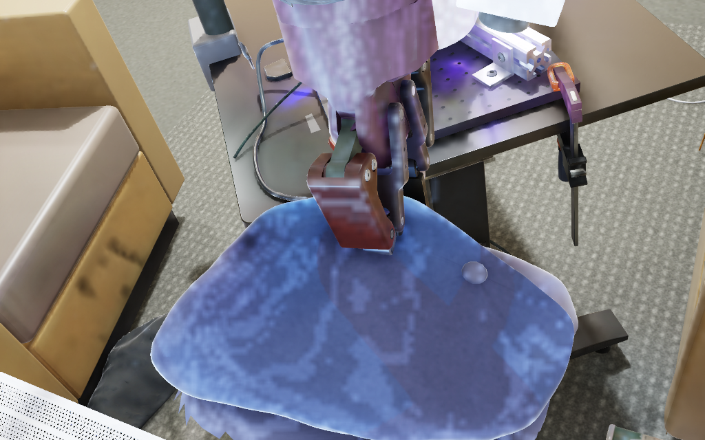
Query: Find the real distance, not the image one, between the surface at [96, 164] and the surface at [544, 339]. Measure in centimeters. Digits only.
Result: 132.4
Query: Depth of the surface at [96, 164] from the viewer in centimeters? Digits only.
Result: 148.5
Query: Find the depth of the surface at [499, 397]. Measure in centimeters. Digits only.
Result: 32.3
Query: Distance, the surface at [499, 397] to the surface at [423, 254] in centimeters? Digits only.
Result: 8.4
